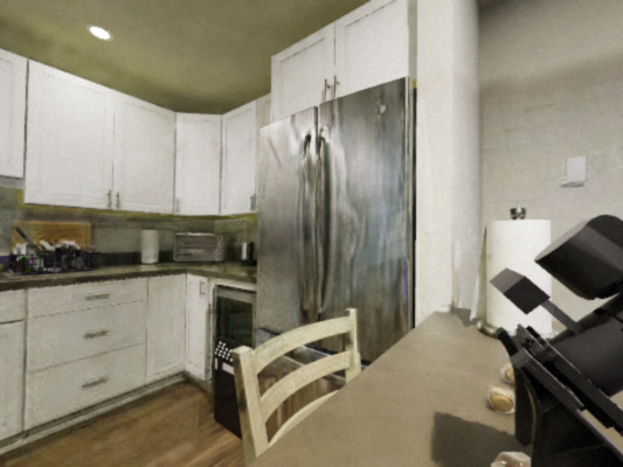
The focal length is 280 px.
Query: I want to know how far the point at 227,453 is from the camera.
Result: 5 feet
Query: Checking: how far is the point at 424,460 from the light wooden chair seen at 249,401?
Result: 1 foot
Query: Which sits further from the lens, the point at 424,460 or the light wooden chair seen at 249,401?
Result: the light wooden chair seen at 249,401
